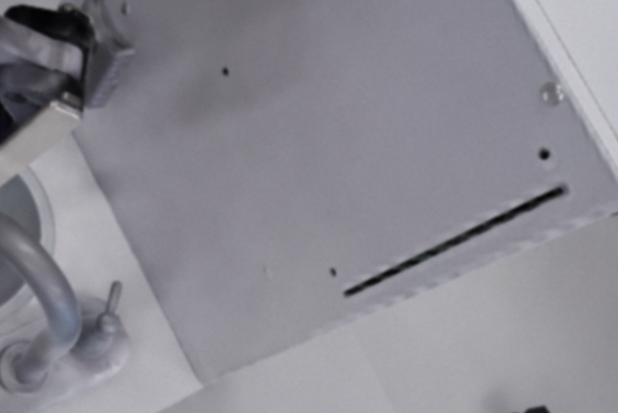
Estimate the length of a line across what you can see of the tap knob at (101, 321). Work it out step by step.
Physical span: about 5.9 cm
Endpoints: (81, 356), (122, 285)
Span in pixels = sqrt((122 - 81)^2 + (356 - 285)^2) = 82 px
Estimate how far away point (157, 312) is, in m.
0.603
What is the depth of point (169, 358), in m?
0.595
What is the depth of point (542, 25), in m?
0.286
